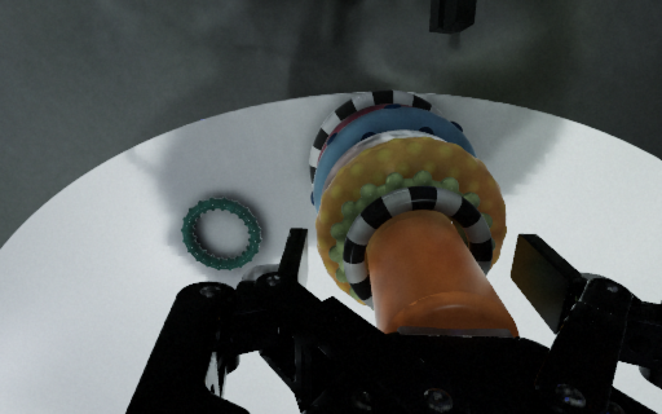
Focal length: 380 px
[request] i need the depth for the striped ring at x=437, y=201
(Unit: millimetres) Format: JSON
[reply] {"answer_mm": 139}
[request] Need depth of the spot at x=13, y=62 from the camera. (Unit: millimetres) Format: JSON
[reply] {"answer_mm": 1214}
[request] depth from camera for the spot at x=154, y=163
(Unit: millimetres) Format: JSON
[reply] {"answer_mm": 283}
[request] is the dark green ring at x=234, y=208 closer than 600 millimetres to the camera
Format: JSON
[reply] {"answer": true}
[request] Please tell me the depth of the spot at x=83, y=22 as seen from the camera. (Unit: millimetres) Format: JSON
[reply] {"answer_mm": 1166}
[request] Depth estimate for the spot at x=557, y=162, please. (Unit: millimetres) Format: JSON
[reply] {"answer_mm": 277}
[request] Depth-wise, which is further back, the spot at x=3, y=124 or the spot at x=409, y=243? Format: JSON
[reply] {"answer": "spot at x=3, y=124"}
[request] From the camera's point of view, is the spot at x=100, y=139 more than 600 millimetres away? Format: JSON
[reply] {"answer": true}
